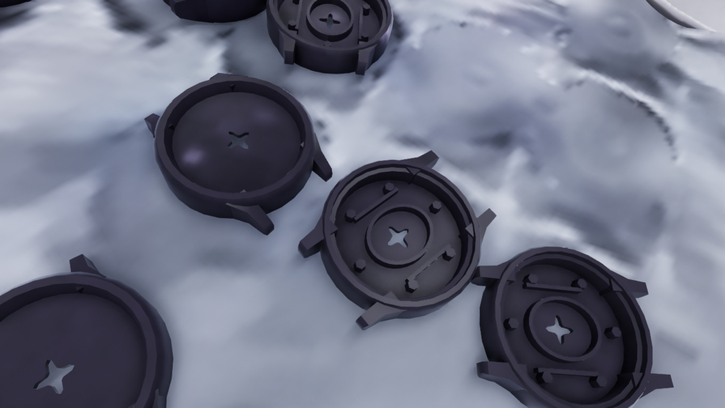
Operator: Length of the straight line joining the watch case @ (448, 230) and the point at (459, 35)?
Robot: About 3.7 inches apart.
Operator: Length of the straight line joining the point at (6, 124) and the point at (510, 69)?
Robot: About 7.0 inches apart.
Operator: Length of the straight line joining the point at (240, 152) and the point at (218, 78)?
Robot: About 1.1 inches apart.
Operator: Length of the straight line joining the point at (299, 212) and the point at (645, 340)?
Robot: About 4.2 inches apart.
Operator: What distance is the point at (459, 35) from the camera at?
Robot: 7.1 inches, roughly.
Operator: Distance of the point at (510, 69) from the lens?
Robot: Around 6.9 inches.
